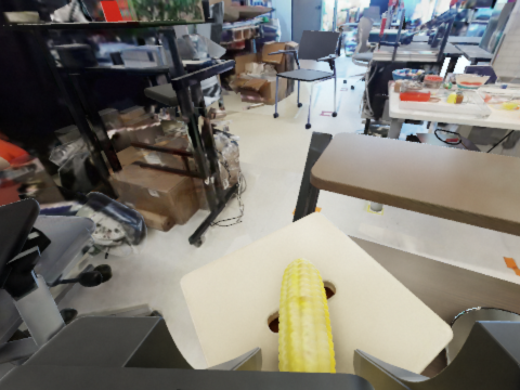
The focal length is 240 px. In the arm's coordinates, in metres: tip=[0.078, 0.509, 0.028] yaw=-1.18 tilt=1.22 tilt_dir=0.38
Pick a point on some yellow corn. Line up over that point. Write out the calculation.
Yellow corn: at (307, 313)
Spot straight below the gripper: (306, 365)
Offset right in the picture ≈ 0.000 m
Offset up in the picture ≈ 0.015 m
Picture right, in the arm's axes = (cos(yaw), sin(yaw)) = (cos(-1.18), sin(-1.18)) = (0.381, -0.925)
Picture up, in the arm's axes = (-sin(yaw), cos(yaw)) = (0.925, 0.381)
Move = offset right × picture right + offset up × picture up = 0.000 × (0.381, -0.925) + 0.015 × (0.925, 0.381) = (0.014, 0.006) m
Goal = tip + move = (0.078, 0.509) + (0.014, 0.006) = (0.092, 0.515) m
Length of the move = √(0.014² + 0.006²) = 0.015 m
Lined up to begin with (within 0.02 m)? 0.015 < 0.02, so yes
